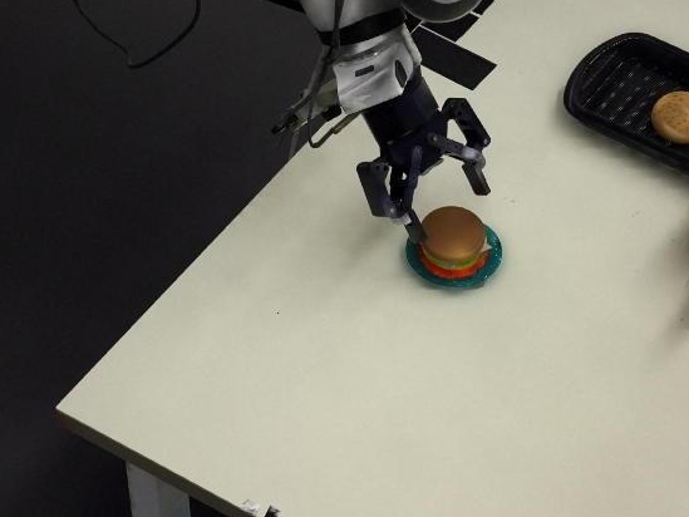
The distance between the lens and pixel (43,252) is 14.0 feet.
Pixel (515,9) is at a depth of 11.4 feet.
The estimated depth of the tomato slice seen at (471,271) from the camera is 10.5 feet.
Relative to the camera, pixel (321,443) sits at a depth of 10.0 feet.
